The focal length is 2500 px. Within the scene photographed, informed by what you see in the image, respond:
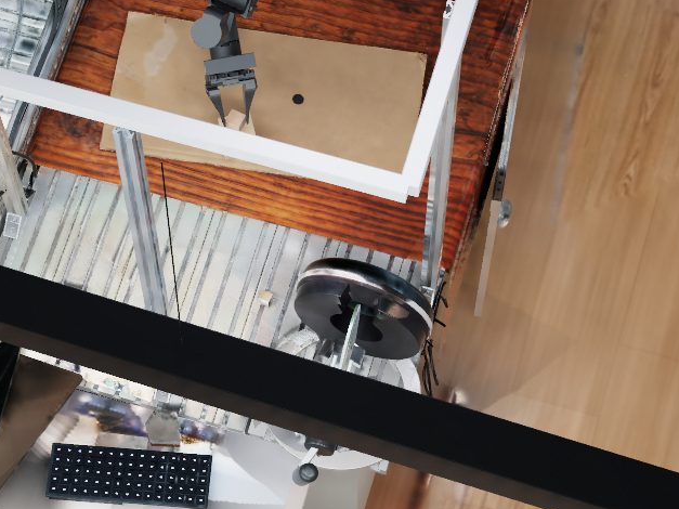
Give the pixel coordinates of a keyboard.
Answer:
(155, 478)

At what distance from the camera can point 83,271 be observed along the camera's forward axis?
456.6 centimetres

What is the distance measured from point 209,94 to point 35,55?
15.21 inches

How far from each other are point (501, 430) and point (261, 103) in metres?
1.938

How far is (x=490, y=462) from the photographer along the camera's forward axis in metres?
2.835

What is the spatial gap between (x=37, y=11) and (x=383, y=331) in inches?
37.12

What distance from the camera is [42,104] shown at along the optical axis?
353.7cm

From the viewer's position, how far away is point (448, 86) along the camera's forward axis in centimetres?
353.4

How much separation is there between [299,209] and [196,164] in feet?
0.698

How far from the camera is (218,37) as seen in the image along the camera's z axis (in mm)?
4430

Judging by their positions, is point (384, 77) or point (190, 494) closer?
point (190, 494)

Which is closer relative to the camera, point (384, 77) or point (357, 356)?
point (357, 356)

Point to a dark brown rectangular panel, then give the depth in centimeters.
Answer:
(29, 405), 444.5 centimeters

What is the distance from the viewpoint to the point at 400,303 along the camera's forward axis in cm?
428.6

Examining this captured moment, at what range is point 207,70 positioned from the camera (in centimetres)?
443.1

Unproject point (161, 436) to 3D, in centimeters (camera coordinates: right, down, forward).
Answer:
(-31.4, 32.3, 443.1)

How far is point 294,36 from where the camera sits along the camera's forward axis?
4760mm

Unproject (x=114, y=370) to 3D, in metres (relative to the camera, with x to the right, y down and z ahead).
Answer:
(-0.263, 0.136, 2.924)

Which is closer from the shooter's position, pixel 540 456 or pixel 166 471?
pixel 540 456
